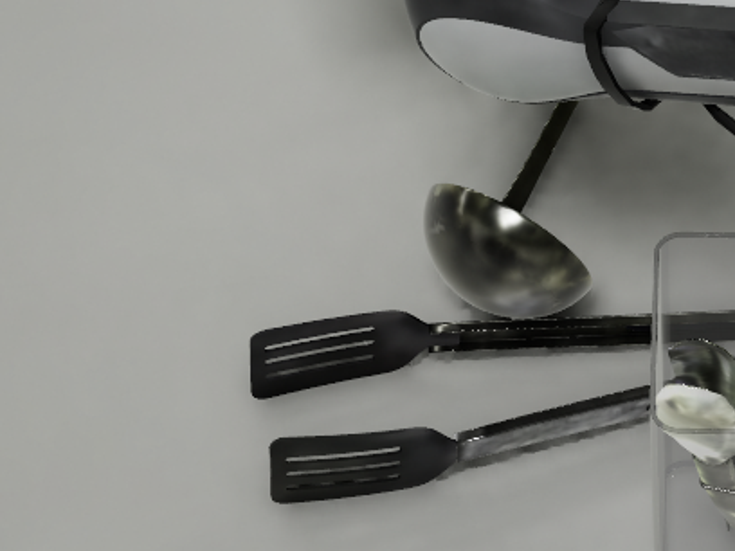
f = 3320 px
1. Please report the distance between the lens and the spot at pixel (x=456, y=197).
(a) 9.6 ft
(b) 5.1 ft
(b) 5.1 ft
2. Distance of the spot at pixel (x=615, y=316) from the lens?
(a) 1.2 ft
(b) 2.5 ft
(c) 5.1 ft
(c) 5.1 ft
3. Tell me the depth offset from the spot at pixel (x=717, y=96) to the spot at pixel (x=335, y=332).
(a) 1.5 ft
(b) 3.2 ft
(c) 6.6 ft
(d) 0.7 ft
(d) 0.7 ft
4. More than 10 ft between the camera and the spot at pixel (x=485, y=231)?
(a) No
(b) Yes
(a) No
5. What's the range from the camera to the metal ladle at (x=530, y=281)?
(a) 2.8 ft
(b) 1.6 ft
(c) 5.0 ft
(c) 5.0 ft
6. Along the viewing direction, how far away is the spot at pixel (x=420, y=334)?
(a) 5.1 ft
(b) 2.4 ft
(a) 5.1 ft
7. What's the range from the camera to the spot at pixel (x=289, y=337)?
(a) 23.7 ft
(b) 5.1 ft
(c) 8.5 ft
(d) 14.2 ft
(b) 5.1 ft
